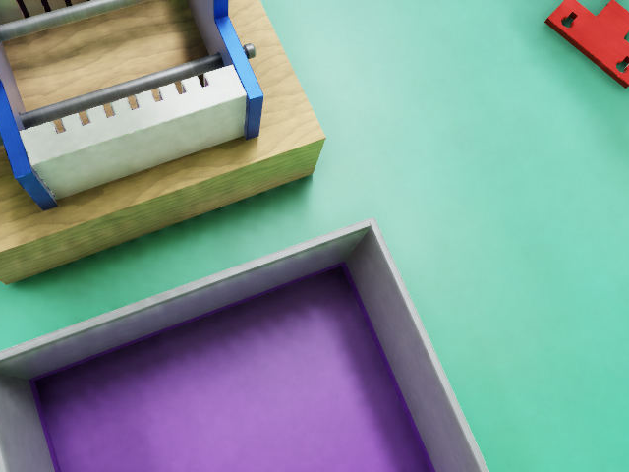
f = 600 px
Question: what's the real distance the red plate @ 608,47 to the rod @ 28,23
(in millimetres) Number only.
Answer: 303

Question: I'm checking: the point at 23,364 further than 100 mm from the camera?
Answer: yes

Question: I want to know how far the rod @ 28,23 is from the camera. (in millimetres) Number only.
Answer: 236

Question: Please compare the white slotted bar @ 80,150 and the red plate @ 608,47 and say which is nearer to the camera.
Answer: white slotted bar

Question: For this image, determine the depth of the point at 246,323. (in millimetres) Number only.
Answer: 269

